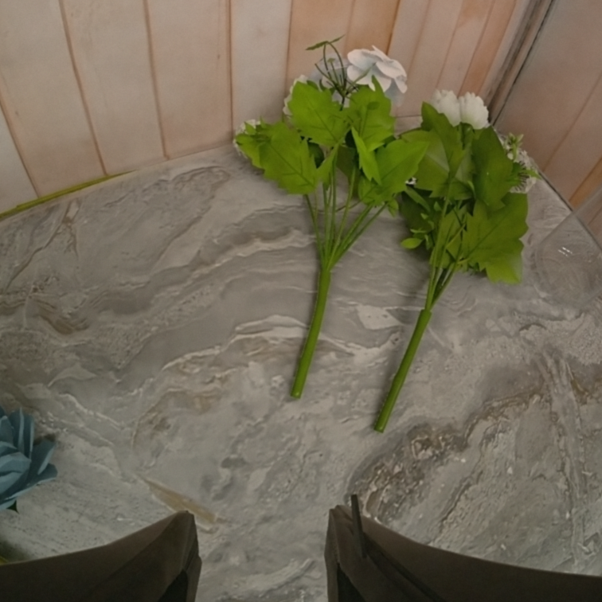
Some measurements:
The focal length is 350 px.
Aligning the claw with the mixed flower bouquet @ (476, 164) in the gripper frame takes 17.0 cm to the right and 16.2 cm up.
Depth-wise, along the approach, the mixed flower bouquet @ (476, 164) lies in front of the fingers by 16.3 cm.
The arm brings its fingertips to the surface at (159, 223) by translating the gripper 8.9 cm to the left, 11.8 cm up and 21.2 cm forward.
